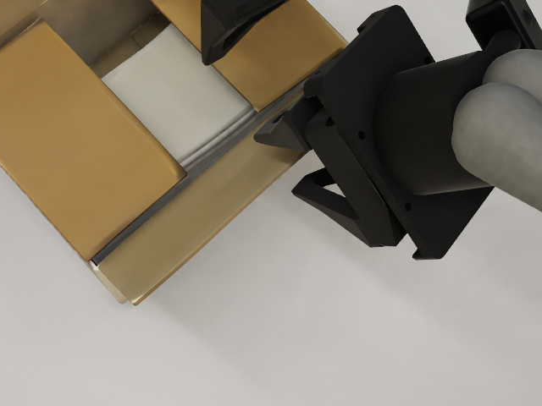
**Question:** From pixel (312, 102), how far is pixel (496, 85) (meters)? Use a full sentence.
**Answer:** The real-world distance between pixel (312, 102) and pixel (496, 85) is approximately 0.090 meters.

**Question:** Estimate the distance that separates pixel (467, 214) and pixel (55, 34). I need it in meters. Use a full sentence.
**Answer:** distance from pixel (467, 214) to pixel (55, 34) is roughly 0.286 meters

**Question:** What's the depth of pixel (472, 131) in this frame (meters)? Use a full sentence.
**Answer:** Pixel (472, 131) has a depth from the camera of 0.367 meters.

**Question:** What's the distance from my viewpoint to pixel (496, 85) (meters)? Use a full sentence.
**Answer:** The z-distance from the camera to pixel (496, 85) is 0.374 meters.

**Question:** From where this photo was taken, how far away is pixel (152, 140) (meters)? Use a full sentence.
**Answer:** The depth of pixel (152, 140) is 0.565 meters.

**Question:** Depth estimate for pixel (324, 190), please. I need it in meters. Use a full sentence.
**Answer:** The range from the camera to pixel (324, 190) is 0.487 meters.

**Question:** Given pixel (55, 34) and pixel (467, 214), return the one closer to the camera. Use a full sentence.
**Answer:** Pixel (55, 34) and pixel (467, 214) differ in depth, and the closer of them is pixel (467, 214).

